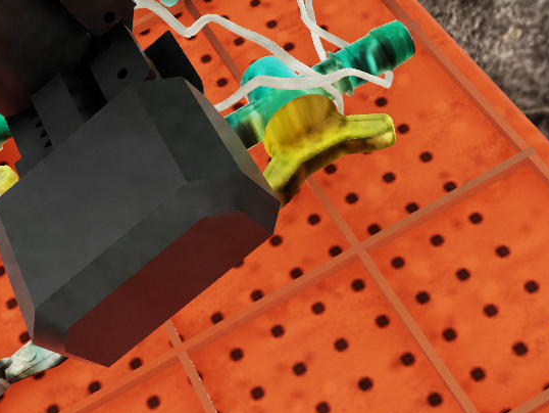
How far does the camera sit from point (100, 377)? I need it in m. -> The camera sees point (100, 377) at a depth of 0.325 m.
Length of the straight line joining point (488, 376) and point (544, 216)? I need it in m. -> As the crow flies, point (488, 376) to point (544, 216) is 0.062 m.
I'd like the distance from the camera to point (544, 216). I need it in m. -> Seen from the camera, point (544, 216) lies at a depth of 0.325 m.
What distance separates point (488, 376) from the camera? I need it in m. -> From where the picture was taken, point (488, 376) is about 0.299 m away.
